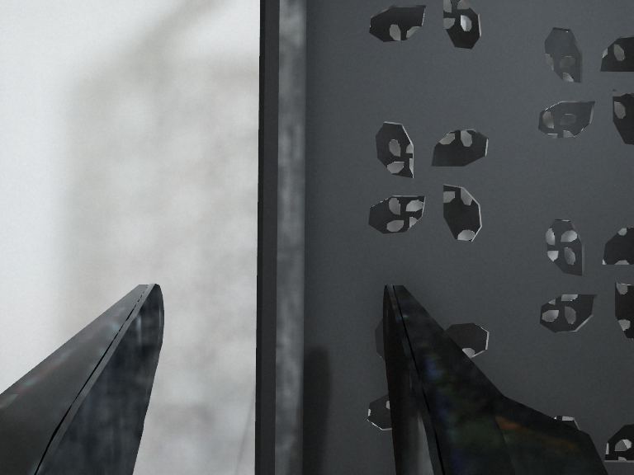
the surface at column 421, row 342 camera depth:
0.07 metres.
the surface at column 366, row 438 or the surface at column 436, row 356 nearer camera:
The surface at column 436, row 356.
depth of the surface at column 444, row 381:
0.06 metres.
